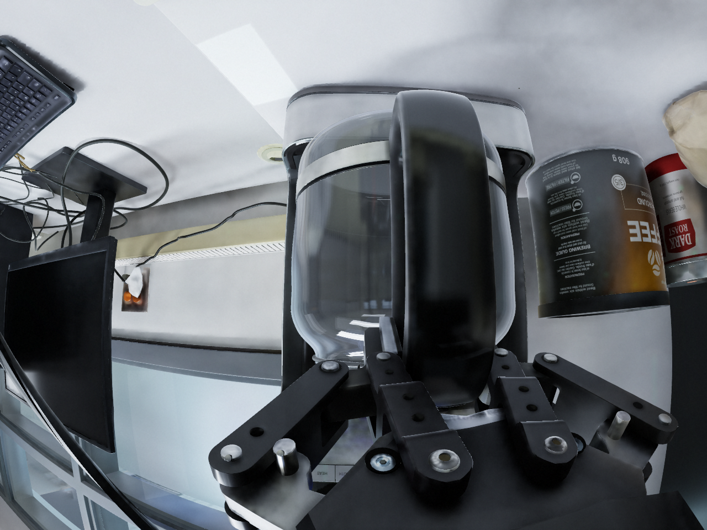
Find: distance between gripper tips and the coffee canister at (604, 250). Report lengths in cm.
24.3 cm
